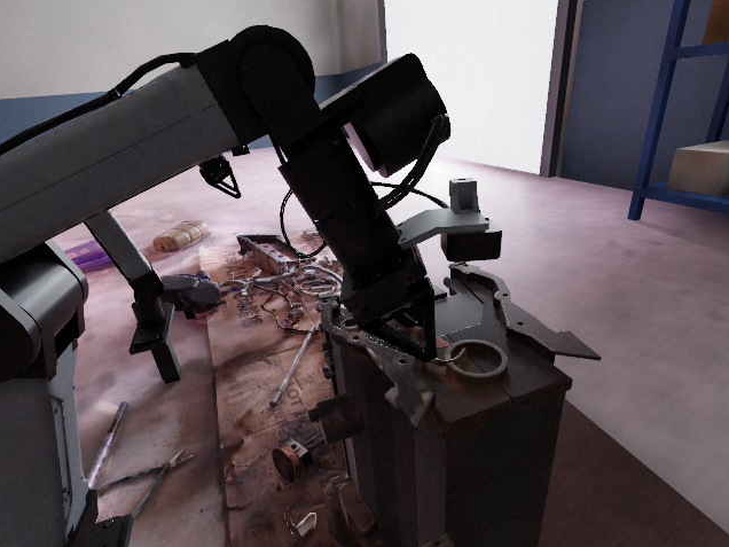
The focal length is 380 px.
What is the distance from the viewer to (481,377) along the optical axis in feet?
1.118

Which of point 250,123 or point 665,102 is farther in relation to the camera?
point 665,102

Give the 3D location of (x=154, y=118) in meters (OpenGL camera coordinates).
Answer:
(-0.129, 0.095, -0.232)

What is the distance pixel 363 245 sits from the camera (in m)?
0.290

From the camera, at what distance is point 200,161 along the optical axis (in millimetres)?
253

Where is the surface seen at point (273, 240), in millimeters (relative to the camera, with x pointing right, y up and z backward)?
(-449, 164, -1867)

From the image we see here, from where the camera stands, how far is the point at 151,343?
2.956ft

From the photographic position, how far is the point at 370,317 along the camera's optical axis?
0.297m

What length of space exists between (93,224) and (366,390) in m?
0.752

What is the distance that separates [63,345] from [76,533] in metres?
0.195

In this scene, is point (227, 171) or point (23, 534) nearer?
point (23, 534)

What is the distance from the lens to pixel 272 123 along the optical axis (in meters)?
0.238

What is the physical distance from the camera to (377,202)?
0.909ft

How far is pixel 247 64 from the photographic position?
222 millimetres

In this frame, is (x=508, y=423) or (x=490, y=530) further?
(x=490, y=530)

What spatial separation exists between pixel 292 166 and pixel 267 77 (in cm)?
6.0

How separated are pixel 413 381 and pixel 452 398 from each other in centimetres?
3.7
